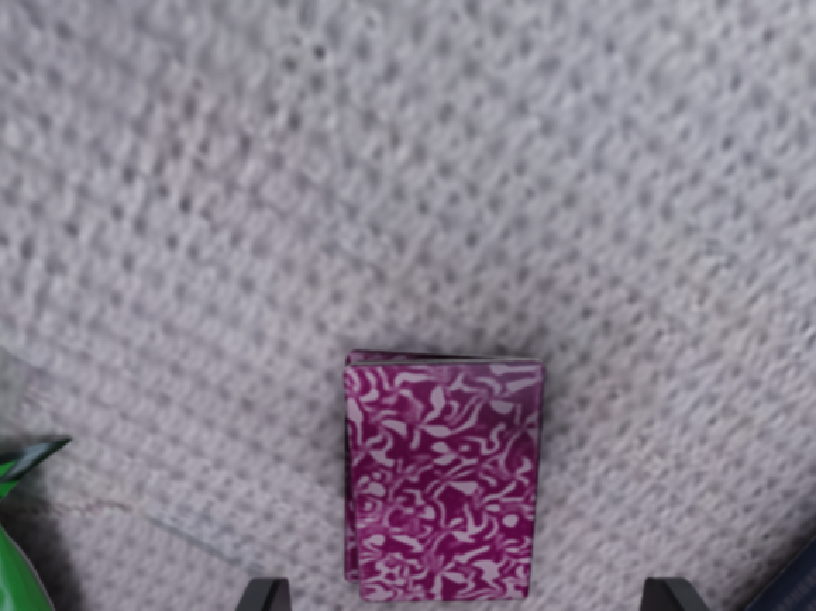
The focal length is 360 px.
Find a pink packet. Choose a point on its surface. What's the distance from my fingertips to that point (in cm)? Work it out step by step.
Where the fingertips would meet: at (464, 589), depth ≈ 8.2 cm
Pink packet: at (426, 425), depth ≈ 10.4 cm
Ahead = object depth − fingertip depth = 10.4 − 8.2 = 2.2 cm
Right of the fingertips ≈ -0.9 cm
Down from the fingertips ≈ -3.0 cm
Total distance = √(ahead² + right² + down²) = √(2.2² + (-0.9)² + (-3.0)²) = 3.8 cm
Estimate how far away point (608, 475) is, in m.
0.12
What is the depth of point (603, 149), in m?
0.09
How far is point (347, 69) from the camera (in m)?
0.09
